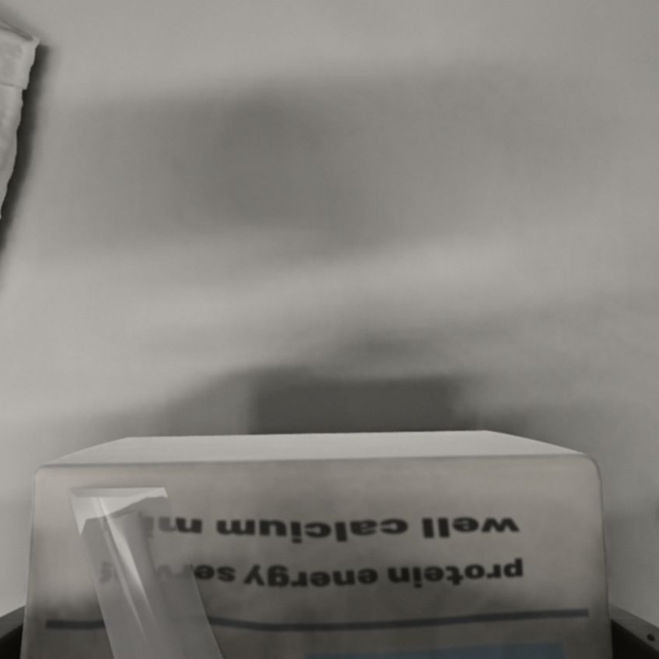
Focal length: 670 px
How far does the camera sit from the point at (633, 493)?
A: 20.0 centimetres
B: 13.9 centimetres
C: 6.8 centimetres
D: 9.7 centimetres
B: 13.9 centimetres

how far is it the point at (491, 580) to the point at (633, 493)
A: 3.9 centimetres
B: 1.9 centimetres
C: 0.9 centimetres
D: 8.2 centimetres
D: 8.2 centimetres

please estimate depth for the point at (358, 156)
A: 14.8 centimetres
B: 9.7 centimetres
A: 14.8 centimetres

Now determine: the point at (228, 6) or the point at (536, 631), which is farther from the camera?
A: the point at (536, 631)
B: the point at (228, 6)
B: the point at (228, 6)

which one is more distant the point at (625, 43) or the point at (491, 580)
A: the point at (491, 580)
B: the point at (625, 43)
B: the point at (625, 43)

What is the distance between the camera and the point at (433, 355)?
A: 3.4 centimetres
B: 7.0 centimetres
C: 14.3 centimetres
C: 14.3 centimetres

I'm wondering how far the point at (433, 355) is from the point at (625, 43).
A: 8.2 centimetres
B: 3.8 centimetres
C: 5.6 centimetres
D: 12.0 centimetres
A: 8.2 centimetres

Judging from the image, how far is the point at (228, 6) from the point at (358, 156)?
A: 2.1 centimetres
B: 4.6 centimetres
B: 4.6 centimetres

